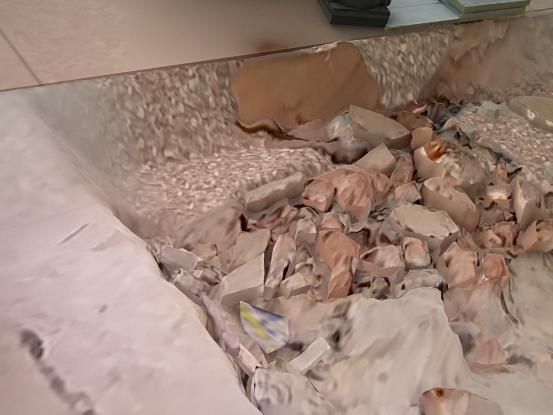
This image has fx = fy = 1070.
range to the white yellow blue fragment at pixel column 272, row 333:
78.7 cm
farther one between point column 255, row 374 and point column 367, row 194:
point column 367, row 194
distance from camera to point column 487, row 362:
81.8 cm
